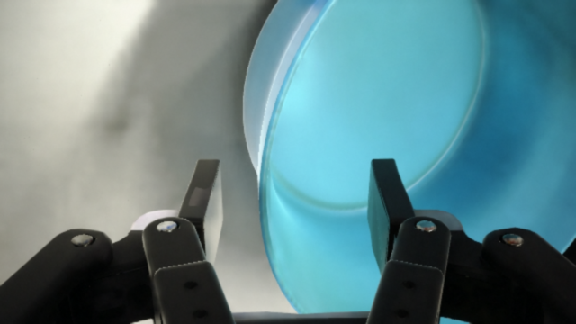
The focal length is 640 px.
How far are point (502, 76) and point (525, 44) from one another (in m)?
0.021

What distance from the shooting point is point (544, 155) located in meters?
0.292

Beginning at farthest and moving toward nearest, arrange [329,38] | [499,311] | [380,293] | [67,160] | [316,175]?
[316,175]
[329,38]
[67,160]
[499,311]
[380,293]

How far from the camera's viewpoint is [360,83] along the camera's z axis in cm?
27.6

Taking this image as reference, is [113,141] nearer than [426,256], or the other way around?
[426,256]

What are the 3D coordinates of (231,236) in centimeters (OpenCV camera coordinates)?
(-2.4, 3.2, 27.9)

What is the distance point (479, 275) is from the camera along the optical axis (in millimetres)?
145

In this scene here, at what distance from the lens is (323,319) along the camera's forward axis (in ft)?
0.410

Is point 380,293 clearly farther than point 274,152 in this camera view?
No

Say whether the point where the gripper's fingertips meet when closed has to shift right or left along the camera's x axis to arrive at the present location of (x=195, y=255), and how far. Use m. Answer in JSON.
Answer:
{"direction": "left", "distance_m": 0.022}

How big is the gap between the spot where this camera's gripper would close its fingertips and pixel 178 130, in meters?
0.069

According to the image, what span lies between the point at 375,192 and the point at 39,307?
93 mm

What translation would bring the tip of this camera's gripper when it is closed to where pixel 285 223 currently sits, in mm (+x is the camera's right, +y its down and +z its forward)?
(-3, 15, 40)

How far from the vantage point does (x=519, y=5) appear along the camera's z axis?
27.5 cm

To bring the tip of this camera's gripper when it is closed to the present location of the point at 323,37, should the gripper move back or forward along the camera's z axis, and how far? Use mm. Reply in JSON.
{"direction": "forward", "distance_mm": 60}

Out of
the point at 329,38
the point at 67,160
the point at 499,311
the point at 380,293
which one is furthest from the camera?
the point at 329,38

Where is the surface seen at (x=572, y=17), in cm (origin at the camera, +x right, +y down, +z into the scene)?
(11.7, -5.9, 26.3)

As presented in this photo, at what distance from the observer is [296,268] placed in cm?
23.4

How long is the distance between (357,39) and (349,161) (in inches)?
2.21

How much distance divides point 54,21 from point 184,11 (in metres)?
0.045

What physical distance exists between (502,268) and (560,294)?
0.050ft

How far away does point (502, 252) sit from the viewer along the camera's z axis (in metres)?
0.141

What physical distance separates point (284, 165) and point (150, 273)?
141mm

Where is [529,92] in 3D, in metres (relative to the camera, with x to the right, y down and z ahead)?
(0.110, -0.032, 0.293)

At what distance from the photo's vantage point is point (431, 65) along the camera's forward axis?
29.2 centimetres

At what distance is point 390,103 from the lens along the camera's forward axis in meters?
0.289

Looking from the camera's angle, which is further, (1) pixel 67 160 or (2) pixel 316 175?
(2) pixel 316 175
